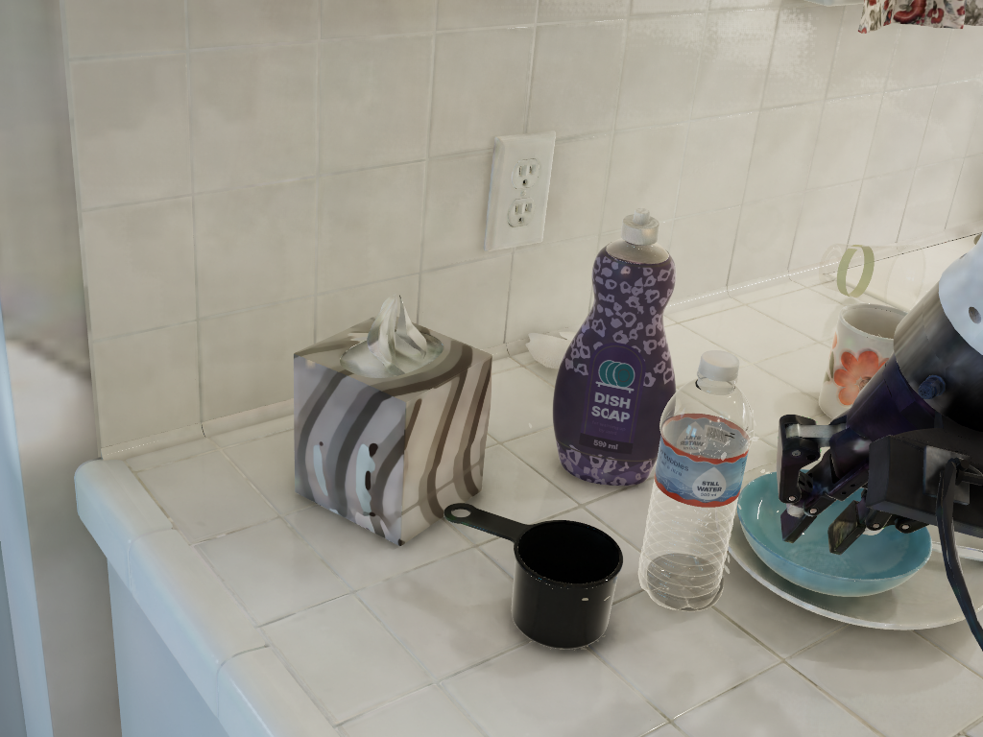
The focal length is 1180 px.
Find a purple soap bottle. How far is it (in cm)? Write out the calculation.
Pixel: (617, 369)
Opposite edges: (568, 347), (674, 377)
Size in the image = √((674 − 568)² + (377 − 347)²) = 110 px
True size ≈ 9.2 cm
Depth = focal length × true size / size in the image = 1180 × 9.2 / 110 = 98.7 cm
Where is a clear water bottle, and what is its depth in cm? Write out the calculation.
Pixel: (683, 503)
Opposite edges: (653, 483), (737, 500)
Size in the image = √((737 − 653)² + (500 − 483)²) = 86 px
True size ≈ 6.0 cm
Depth = focal length × true size / size in the image = 1180 × 6.0 / 86 = 82.3 cm
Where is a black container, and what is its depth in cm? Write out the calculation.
Pixel: (571, 564)
Opposite edges: (518, 628), (535, 524)
Size in the image = √((535 − 518)² + (628 − 524)²) = 105 px
True size ≈ 7.5 cm
Depth = focal length × true size / size in the image = 1180 × 7.5 / 105 = 84.3 cm
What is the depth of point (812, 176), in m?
1.417
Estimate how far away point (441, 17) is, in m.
1.005
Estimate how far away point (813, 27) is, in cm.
130.2
